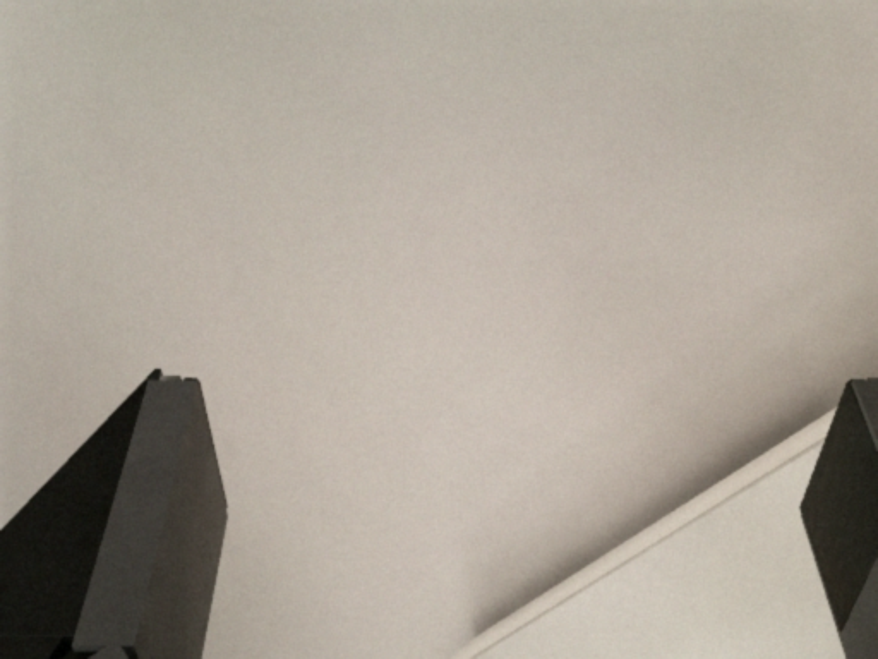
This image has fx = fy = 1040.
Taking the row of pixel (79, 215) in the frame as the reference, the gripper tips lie below it.
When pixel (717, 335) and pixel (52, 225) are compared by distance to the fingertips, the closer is pixel (717, 335).
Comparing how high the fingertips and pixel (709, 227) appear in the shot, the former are lower.
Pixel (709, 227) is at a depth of 0.31 metres.
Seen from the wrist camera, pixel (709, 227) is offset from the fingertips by 0.07 metres right.
